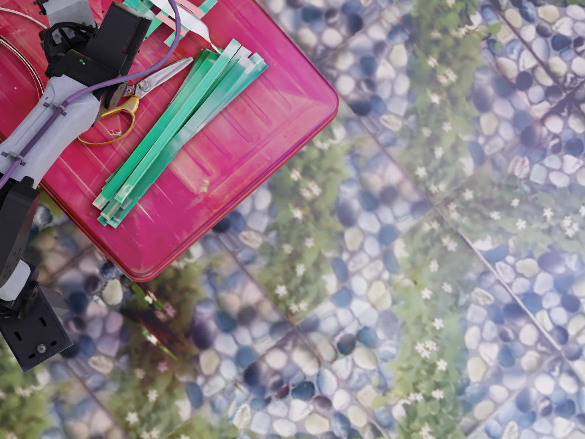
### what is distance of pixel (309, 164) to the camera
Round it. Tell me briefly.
The camera sees pixel (309, 164) at a depth of 2.0 m.

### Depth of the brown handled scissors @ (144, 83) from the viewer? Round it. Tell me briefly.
From the lens, the brown handled scissors @ (144, 83) is about 1.4 m away.

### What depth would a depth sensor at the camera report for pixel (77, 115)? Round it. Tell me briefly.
The range from the camera to pixel (77, 115) is 1.1 m.

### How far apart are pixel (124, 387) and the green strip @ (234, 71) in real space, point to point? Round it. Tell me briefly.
Taking depth into account, pixel (124, 387) and the green strip @ (234, 71) are 0.7 m apart.

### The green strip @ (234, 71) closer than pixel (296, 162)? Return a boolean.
True

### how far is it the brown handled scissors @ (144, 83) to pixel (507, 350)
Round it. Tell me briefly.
Going straight from the brown handled scissors @ (144, 83) to pixel (507, 350) covers 1.0 m.

